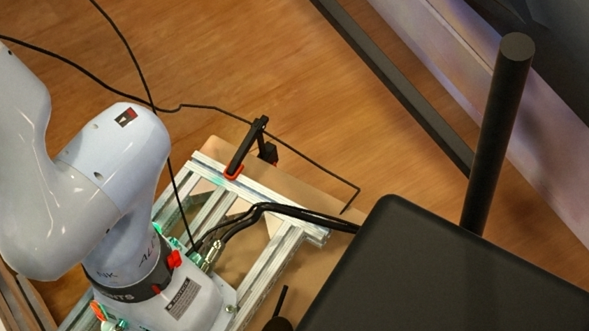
> When you look at this photo, can you tell me which of the two, pixel (151,12) or pixel (460,39), is positioned farther away from the camera that took it?
(a) pixel (460,39)
(b) pixel (151,12)
b
> camera to pixel (185,304) longer than camera to pixel (147,45)?
(a) Yes
(b) No
b
> Estimate how far from the lens pixel (545,311) is.
(a) 2.36 m
(b) 1.24 m
b
> More than 2 m between the camera and pixel (373,230)?
(a) No
(b) Yes
a
> Between pixel (460,39) and pixel (545,311), what's the distance?
(a) 1.25 m
(b) 2.39 m
a
> Say the depth of pixel (124,65).
(a) 2.70 m
(b) 0.58 m
(c) 5.79 m
(d) 1.26 m
a
